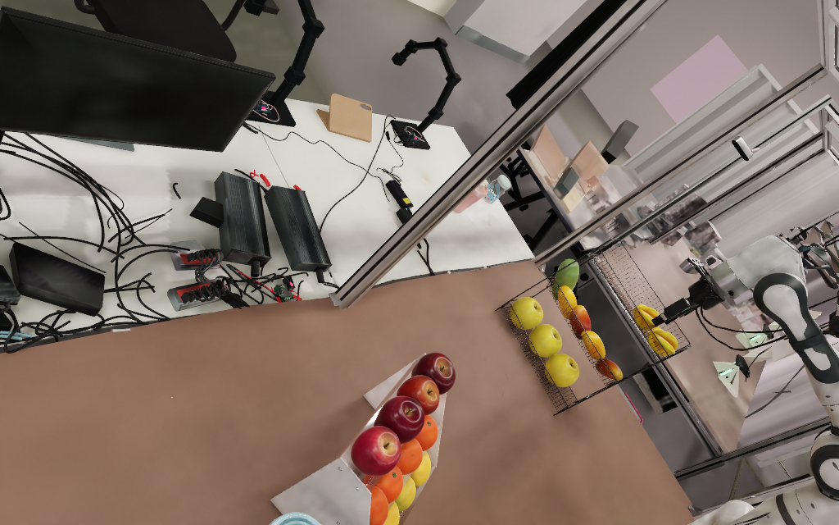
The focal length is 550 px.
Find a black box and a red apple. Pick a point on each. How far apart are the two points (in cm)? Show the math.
Black box: at (88, 289), depth ≈ 96.8 cm
Red apple: at (371, 456), depth ≈ 89.4 cm
Difference in the image plane ≈ 57.3 cm
Depth difference = 96.8 − 89.4 = 7.4 cm
Straight-line distance = √(difference in the image plane² + depth difference²) = √(57.3² + 7.4²) = 57.8 cm
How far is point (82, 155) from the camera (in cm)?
115.2
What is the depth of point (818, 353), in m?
1.188
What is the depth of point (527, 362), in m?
1.871
